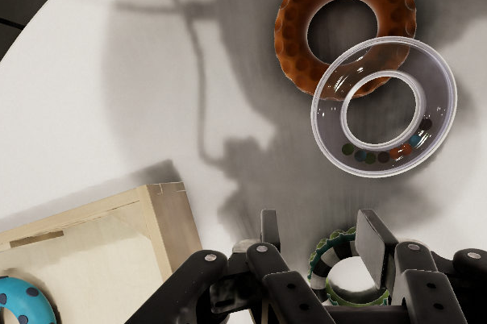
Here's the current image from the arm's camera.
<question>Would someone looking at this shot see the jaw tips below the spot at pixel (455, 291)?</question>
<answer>No</answer>
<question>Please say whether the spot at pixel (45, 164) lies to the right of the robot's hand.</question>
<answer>No</answer>
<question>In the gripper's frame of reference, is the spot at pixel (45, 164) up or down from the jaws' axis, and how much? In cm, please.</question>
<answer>Down 1.2 cm</answer>
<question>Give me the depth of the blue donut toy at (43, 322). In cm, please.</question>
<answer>30.3 cm</answer>
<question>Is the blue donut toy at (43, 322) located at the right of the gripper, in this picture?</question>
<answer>No</answer>
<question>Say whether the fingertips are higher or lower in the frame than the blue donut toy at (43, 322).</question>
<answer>Higher</answer>
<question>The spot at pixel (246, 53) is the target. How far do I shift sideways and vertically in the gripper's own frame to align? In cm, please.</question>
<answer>Left 3.7 cm, up 8.1 cm</answer>
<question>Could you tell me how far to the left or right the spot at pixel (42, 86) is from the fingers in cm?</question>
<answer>Left 22.0 cm</answer>
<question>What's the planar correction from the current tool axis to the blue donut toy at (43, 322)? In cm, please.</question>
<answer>Left 21.4 cm, down 13.7 cm</answer>
